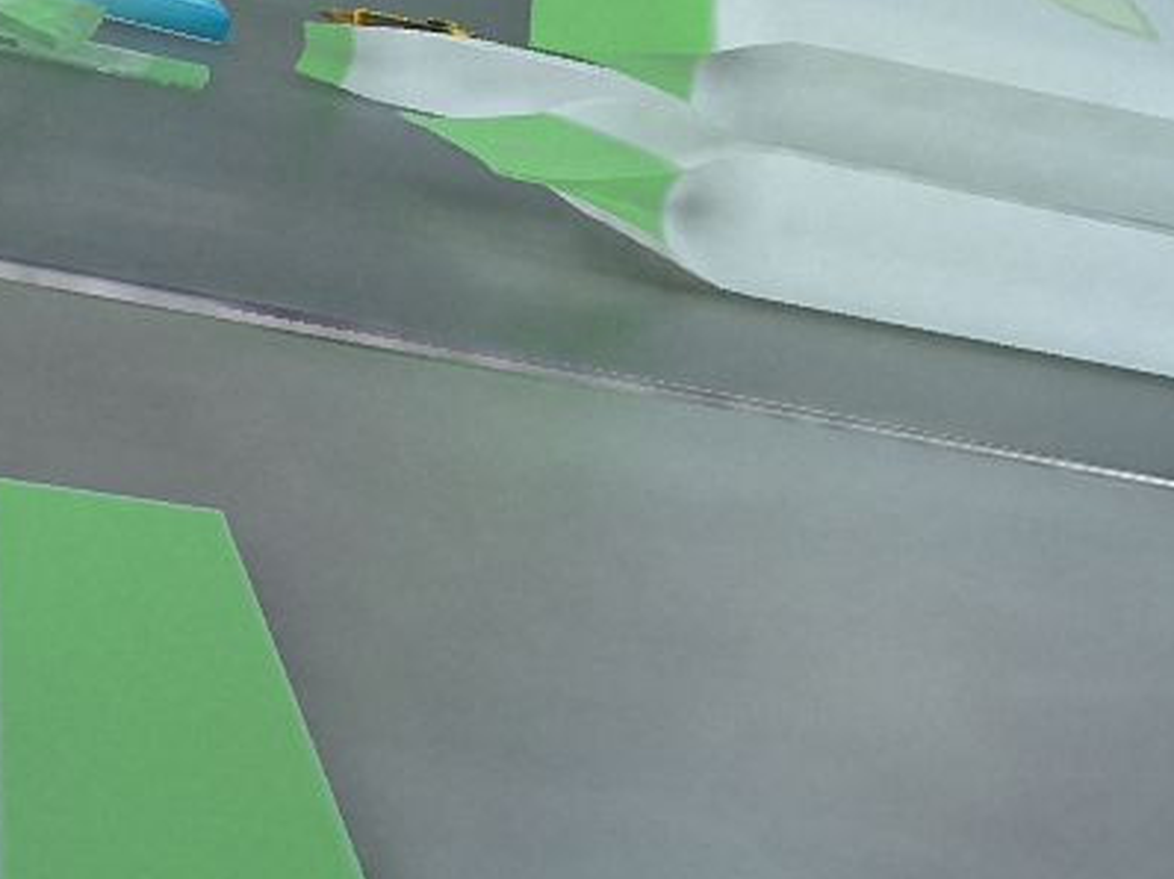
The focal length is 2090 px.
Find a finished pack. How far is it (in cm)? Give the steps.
Position in the image: (977, 246)
Edges: (859, 315), (891, 171)
Apparent span = √((891 − 859)² + (315 − 171)²) = 148 px
Physical span ≈ 3.4 cm
Distance from the camera = focal length × physical span / apparent span = 2090 × 3.4 / 148 = 48.0 cm
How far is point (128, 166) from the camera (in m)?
0.49
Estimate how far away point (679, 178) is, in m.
0.48
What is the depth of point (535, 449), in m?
0.28
